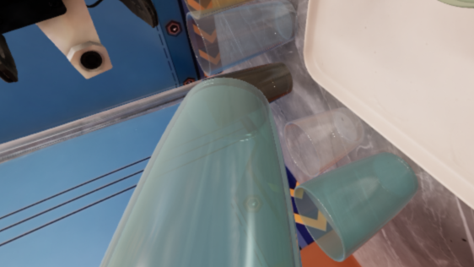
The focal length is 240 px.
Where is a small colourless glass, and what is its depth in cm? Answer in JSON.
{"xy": [321, 146], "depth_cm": 27.1}
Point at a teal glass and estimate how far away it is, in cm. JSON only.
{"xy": [356, 204], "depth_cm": 22.5}
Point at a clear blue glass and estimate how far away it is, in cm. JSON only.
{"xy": [245, 27], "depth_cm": 30.6}
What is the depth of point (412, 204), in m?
0.278
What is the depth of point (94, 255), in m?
0.508
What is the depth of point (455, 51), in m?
0.182
